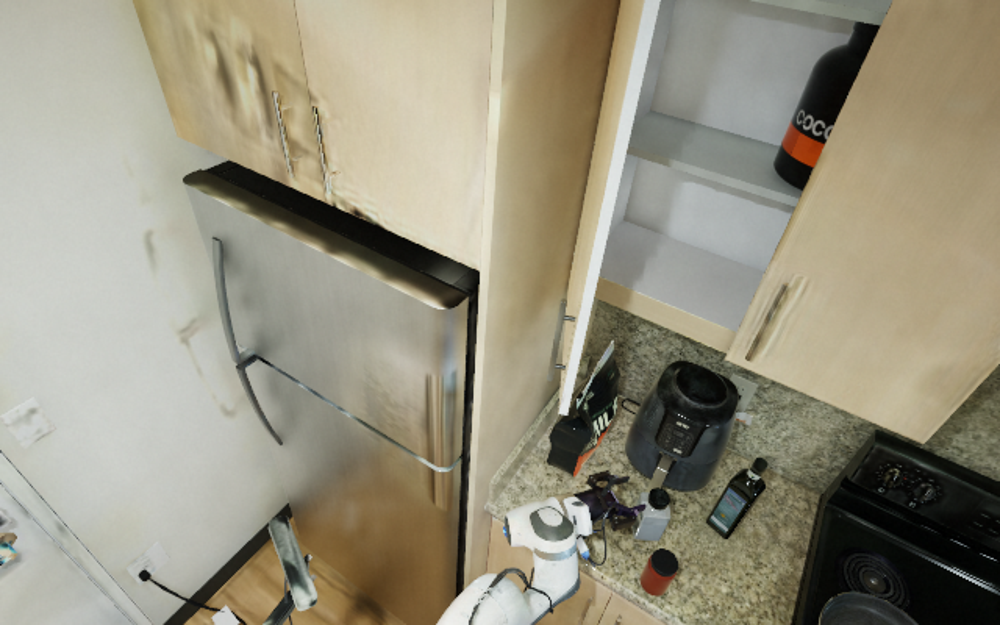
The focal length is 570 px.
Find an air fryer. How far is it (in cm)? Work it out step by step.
Location: (691, 399)
Endpoints: (670, 454), (711, 370)
Span in pixels = sqrt((711 - 670)^2 + (454 - 370)^2) = 93 px
Physical span ≈ 26.4 cm
Depth = focal length * physical span / span in pixels = 570 * 26.4 / 93 = 161.8 cm
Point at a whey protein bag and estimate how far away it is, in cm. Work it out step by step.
Location: (571, 430)
Endpoints: (556, 466), (618, 367)
Span in pixels = sqrt((618 - 556)^2 + (466 - 367)^2) = 117 px
Physical span ≈ 35.2 cm
Depth = focal length * physical span / span in pixels = 570 * 35.2 / 117 = 171.5 cm
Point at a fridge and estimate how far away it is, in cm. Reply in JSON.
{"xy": [283, 292], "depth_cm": 126.9}
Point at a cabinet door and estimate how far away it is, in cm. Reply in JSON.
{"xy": [641, 30], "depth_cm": 66.0}
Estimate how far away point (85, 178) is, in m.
1.251
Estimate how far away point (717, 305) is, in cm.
131.5
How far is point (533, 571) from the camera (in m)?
1.279
